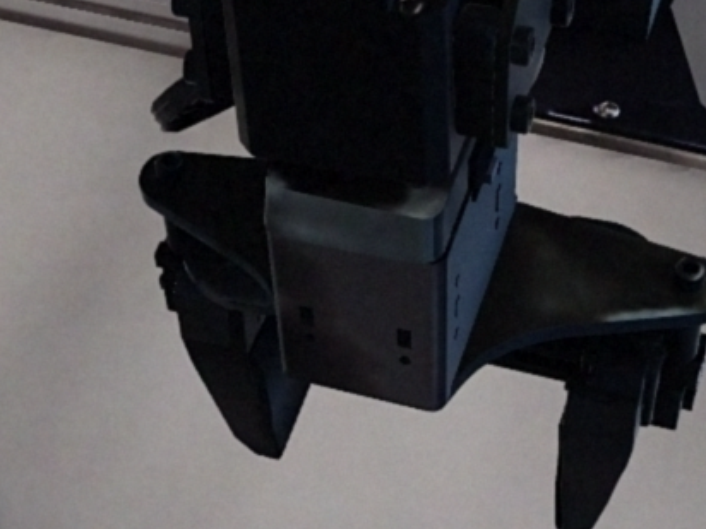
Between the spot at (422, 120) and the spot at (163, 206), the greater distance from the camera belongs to the spot at (163, 206).
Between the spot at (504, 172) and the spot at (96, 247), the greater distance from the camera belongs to the spot at (96, 247).
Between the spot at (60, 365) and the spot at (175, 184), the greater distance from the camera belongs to the spot at (60, 365).
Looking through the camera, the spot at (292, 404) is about 343 millimetres away.
